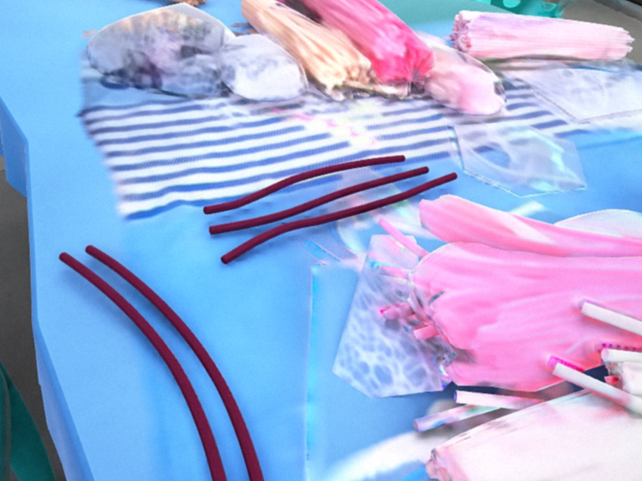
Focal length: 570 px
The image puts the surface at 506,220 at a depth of 39.3 cm.
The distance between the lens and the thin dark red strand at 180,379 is 35.2 cm.
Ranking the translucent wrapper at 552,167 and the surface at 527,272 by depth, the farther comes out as the translucent wrapper at 552,167.
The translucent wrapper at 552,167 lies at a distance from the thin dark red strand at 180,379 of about 48.6 cm.
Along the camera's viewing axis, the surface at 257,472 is 30.9 cm out.
